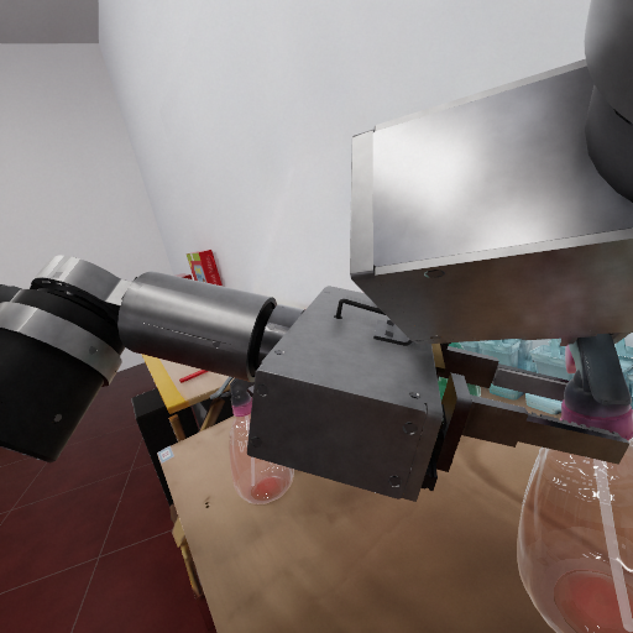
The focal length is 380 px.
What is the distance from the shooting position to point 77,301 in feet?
0.716

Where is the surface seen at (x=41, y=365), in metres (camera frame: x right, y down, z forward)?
(-0.140, 0.025, 0.195)

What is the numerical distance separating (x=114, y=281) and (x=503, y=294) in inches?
8.48

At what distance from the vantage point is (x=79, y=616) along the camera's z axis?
4.236ft

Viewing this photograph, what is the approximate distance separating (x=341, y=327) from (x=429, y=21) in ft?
2.402

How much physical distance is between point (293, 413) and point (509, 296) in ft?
0.302

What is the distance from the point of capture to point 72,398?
0.674ft

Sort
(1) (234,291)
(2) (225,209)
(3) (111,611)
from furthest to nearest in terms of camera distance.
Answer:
(2) (225,209), (3) (111,611), (1) (234,291)

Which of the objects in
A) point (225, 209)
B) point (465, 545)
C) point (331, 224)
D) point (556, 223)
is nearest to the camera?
point (556, 223)

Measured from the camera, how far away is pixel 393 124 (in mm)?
98

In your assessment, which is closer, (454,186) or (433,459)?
(454,186)

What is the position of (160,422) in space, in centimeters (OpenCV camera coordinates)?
(-64.1, 43.3, 156.3)

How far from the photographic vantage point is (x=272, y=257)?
5.346 feet

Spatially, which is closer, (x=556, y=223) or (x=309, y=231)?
(x=556, y=223)

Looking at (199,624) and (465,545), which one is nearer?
(465,545)

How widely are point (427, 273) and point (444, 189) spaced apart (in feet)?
0.064

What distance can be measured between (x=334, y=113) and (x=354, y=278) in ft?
3.370

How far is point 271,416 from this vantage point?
15.6cm

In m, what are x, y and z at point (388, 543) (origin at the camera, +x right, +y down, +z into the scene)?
(0.080, 0.251, 0.422)

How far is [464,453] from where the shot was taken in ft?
1.752

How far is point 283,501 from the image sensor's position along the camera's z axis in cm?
52.2

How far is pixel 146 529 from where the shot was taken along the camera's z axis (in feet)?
5.323

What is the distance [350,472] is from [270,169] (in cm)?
138.3
